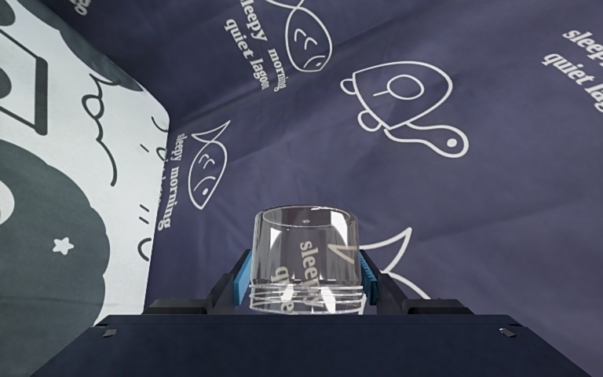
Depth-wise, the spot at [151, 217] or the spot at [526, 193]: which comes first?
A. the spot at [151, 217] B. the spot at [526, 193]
B
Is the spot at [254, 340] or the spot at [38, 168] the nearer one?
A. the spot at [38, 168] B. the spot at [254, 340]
B
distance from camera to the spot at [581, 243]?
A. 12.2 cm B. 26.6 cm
B
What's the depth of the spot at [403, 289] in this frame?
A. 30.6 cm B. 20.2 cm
A
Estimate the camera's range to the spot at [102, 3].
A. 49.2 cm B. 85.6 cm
A
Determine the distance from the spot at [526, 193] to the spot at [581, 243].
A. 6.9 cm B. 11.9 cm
A
